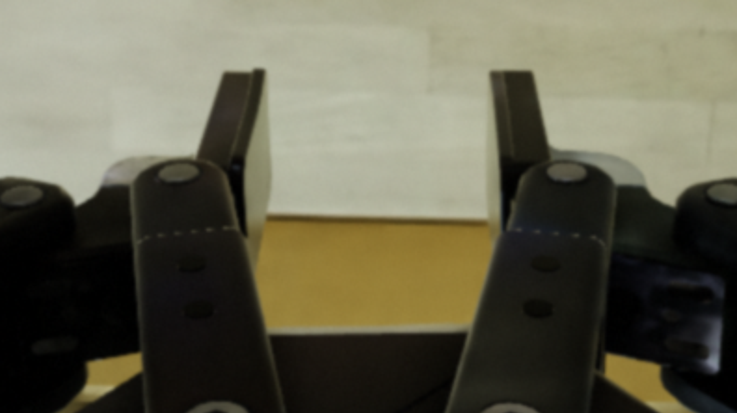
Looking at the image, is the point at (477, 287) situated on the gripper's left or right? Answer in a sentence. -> Horizontally, the point at (477, 287) is offset from the gripper to the right.
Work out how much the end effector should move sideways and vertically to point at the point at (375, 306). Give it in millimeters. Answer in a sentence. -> Aligning the claw with the point at (375, 306) in the gripper frame takes 7 millimetres to the left and 246 millimetres down.
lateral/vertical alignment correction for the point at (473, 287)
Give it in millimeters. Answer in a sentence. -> For a straight-on approach to the point at (473, 287), shift the end effector 39 millimetres to the right and 247 millimetres down.
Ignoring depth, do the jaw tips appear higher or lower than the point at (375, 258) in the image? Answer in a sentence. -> In the image, the jaw tips appear higher than the point at (375, 258).
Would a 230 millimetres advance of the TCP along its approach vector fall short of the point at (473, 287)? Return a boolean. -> True
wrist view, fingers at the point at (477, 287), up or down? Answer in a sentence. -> For the fingers to point right at the point at (477, 287), the wrist-cam view says move down.
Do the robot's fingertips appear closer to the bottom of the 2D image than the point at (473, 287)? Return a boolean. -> False.
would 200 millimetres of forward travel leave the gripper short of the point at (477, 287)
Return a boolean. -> True
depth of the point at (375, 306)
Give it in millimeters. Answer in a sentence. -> The distance from the camera to the point at (375, 306) is 639 millimetres.
